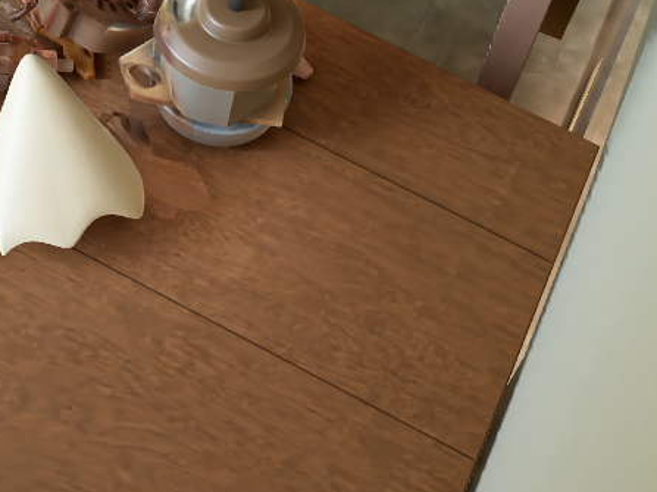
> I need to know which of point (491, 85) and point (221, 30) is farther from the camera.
Point (491, 85)
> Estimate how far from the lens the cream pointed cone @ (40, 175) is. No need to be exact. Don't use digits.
One hundred eleven centimetres
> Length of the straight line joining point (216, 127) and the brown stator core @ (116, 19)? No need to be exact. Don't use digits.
Eleven centimetres
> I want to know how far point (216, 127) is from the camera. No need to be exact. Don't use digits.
One hundred twenty-one centimetres
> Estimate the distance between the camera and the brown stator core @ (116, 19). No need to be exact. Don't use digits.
One hundred twenty-two centimetres
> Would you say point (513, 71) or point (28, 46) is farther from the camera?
Point (513, 71)
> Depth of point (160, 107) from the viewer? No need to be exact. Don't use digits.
One hundred twenty-three centimetres
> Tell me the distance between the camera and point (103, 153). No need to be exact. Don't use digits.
One hundred fourteen centimetres
